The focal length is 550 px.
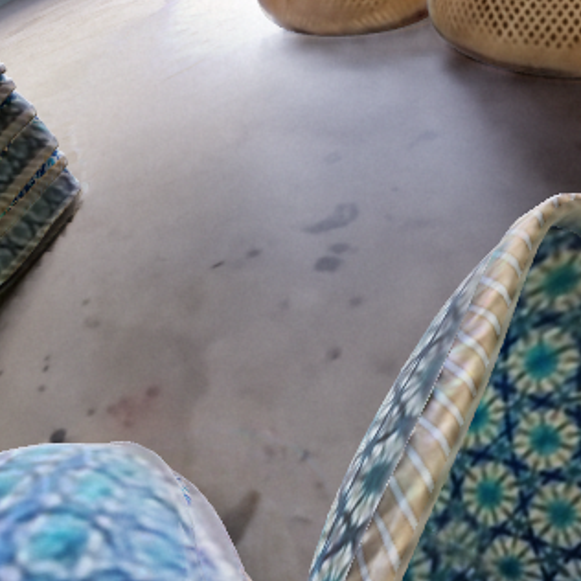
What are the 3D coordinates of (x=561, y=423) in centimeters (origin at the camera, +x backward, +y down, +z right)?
(-25.2, 6.8, 14.0)

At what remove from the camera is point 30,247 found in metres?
0.563

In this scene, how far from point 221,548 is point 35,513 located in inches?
4.48

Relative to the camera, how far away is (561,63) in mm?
596

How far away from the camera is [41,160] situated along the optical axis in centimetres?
56.1

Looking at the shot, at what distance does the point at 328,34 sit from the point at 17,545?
89.2cm

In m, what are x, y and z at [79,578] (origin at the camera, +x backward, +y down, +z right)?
(-0.157, 0.093, -0.075)

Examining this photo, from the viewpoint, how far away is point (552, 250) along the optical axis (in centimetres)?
19.5

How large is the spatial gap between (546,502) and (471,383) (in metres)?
0.187

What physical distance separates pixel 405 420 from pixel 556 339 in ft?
0.404

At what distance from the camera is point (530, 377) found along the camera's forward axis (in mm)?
244

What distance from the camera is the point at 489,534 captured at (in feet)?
0.829

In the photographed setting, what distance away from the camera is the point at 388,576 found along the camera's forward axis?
10.3 centimetres

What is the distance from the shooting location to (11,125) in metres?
0.520

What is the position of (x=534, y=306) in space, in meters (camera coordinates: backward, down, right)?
(-0.221, 0.005, 0.105)

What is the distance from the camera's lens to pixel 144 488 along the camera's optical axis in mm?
237
